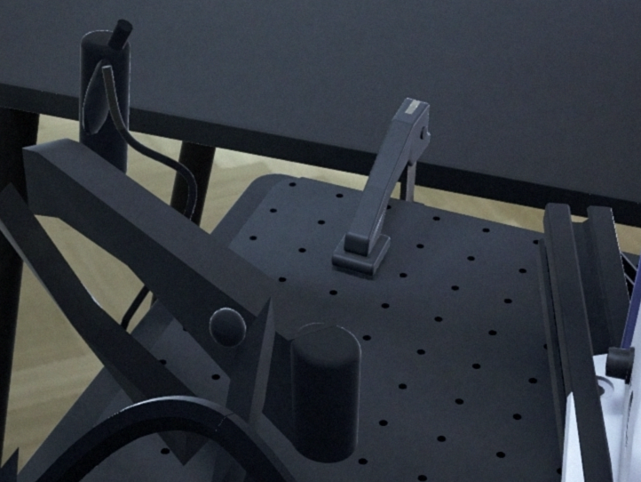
Depth reading at the surface at (x=178, y=177)?
Options: 186.9 cm | 86.9 cm | 402.3 cm | 865.6 cm
Answer: 186.9 cm
Could you estimate how far the surface at (x=472, y=445) is from the camera?
Options: 237.0 cm | 138.6 cm | 81.0 cm | 47.4 cm
Answer: 81.0 cm
Of the surface at (x=546, y=466) and the surface at (x=272, y=86), is the latter farther from the camera?
Options: Yes | No
Answer: Yes
Find the depth of the surface at (x=373, y=32).
Options: 116.4 cm | 81.4 cm | 56.9 cm
Answer: 116.4 cm
Compute the depth of the surface at (x=320, y=105) in camera coordinates.
Options: 210.3 cm | 28.1 cm | 107.5 cm | 54.9 cm
Answer: 107.5 cm
Please report the distance between the lens and the surface at (x=354, y=28).
Options: 38.4 cm | 80.6 cm | 116.8 cm | 55.6 cm
Answer: 116.8 cm
What's the distance between the surface at (x=546, y=466) and the surface at (x=178, y=177)?
Options: 111.7 cm | 76.9 cm | 162.3 cm
Answer: 111.7 cm
